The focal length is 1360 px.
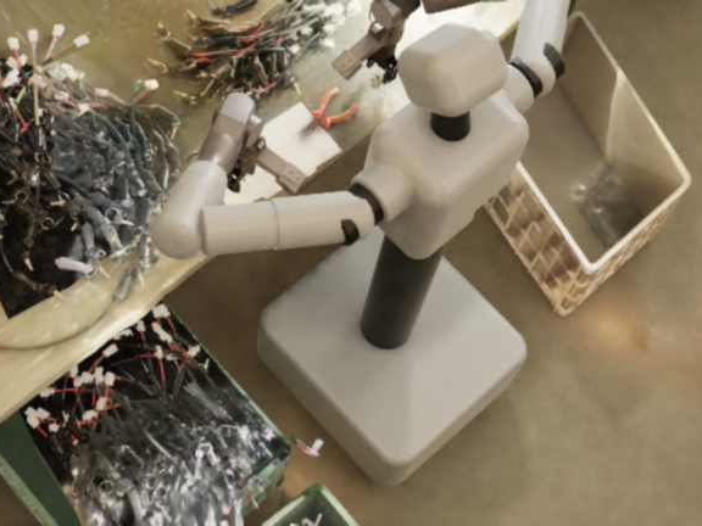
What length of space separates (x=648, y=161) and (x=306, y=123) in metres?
1.12

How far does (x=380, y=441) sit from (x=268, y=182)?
70.7 centimetres

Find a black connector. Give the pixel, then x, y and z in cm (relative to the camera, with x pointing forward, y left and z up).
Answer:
(226, 42), at (296.3, 27.1, 48.1)

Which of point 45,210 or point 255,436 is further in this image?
point 255,436

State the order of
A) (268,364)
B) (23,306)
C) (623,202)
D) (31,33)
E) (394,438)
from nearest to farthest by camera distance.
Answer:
(23,306) → (31,33) → (394,438) → (268,364) → (623,202)

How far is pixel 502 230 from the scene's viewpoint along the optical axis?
3725 millimetres

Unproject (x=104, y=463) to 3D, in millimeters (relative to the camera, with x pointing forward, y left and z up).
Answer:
(2893, 524, -426)

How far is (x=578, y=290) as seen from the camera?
3508 mm

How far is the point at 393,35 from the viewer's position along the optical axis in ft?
9.22

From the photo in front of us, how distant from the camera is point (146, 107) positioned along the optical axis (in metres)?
2.91

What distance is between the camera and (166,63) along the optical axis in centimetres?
296.6

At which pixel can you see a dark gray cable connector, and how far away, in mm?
[122,287], 2739 mm

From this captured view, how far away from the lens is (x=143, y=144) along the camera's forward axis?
2845 mm

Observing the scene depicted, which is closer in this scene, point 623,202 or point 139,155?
point 139,155

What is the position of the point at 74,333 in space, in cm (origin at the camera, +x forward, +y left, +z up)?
(269.7, 54.6, -13.9)

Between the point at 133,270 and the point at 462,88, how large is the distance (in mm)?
876

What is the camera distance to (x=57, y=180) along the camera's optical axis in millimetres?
2768

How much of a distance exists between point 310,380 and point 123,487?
55.5 cm

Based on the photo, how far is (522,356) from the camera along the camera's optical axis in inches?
130.61
